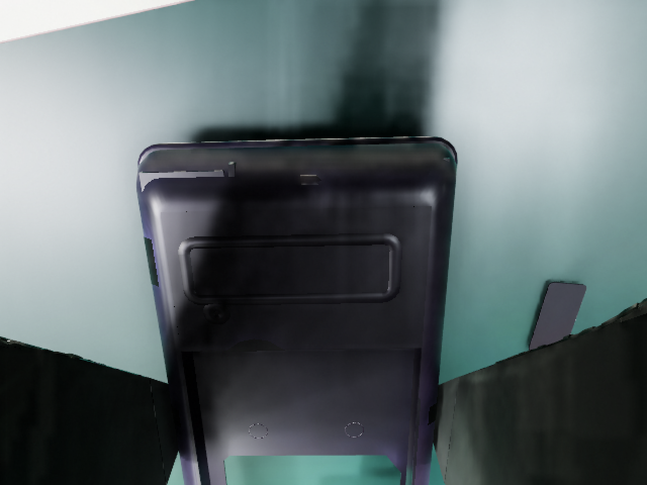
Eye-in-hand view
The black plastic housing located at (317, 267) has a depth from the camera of 7.9 cm.
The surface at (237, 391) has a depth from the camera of 9.6 cm.
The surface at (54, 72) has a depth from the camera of 8.5 cm.
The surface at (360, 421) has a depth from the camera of 9.9 cm.
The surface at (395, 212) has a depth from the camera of 7.6 cm.
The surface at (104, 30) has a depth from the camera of 8.2 cm.
